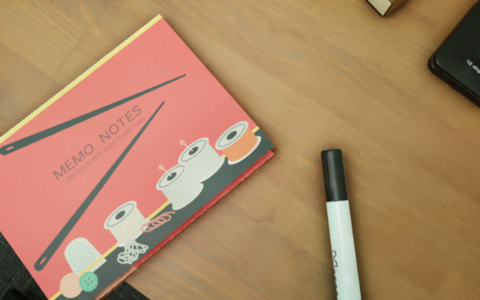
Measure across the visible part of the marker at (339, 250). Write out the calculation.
Real span ≈ 1.5 cm
Opposite edges: (331, 252), (354, 249)
Span in pixels = √((354 − 331)² + (252 − 249)²) = 23 px
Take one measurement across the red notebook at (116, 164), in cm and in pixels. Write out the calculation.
Real span ≈ 17.8 cm
Opposite edges: (13, 249), (217, 81)
Span in pixels = √((217 − 13)² + (249 − 81)²) = 264 px
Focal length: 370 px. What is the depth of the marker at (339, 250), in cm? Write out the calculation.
Depth = focal length × real span / span in pixels = 370 × 1.5 / 23 = 24.1 cm
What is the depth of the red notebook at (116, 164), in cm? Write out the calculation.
Depth = focal length × real span / span in pixels = 370 × 17.8 / 264 = 24.9 cm
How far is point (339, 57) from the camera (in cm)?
27.2
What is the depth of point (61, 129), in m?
0.260
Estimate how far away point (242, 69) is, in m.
0.273
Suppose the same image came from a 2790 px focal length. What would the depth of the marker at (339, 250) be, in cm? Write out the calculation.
Depth = focal length × real span / span in pixels = 2790 × 1.5 / 23 = 182.0 cm
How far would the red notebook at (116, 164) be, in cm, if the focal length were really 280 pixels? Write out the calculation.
Depth = focal length × real span / span in pixels = 280 × 17.8 / 264 = 18.9 cm
